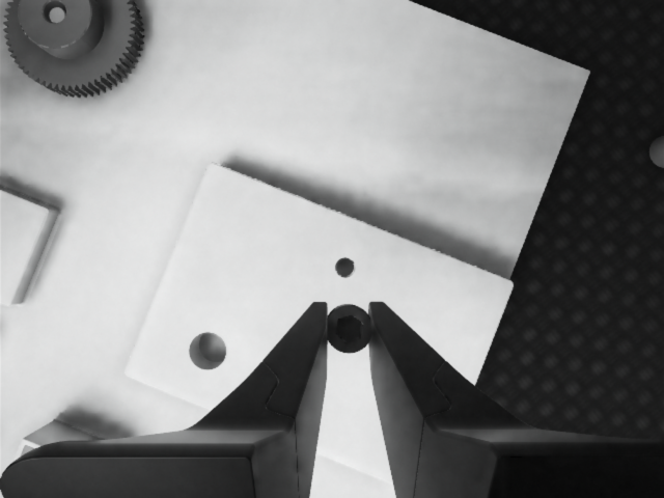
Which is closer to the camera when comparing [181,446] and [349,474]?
[181,446]

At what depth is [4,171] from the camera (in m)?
0.203

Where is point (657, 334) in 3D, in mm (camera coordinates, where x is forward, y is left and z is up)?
(206, -163, -43)

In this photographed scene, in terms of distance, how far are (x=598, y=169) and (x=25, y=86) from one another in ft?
0.948

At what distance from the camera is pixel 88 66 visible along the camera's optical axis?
0.194 m

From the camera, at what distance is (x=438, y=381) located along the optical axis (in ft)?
0.256

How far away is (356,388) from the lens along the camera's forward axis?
0.612ft

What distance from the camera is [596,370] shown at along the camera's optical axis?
0.206 meters

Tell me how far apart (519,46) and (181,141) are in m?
0.173

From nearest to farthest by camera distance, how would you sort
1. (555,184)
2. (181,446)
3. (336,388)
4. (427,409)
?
(181,446) < (427,409) < (336,388) < (555,184)

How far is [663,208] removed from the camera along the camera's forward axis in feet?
0.681

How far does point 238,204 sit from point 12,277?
0.368 feet

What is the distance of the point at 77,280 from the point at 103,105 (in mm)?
87

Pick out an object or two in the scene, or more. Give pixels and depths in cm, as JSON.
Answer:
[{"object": "large grey gear", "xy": [114, 26], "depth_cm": 19.5}, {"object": "small peg", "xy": [356, 332], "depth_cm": 11.5}]

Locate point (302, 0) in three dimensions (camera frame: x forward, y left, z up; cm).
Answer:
(20.4, 1.5, 12.3)

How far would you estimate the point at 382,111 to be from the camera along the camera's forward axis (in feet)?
0.666

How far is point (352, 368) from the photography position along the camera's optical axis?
0.187m

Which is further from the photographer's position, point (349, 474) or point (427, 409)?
point (349, 474)
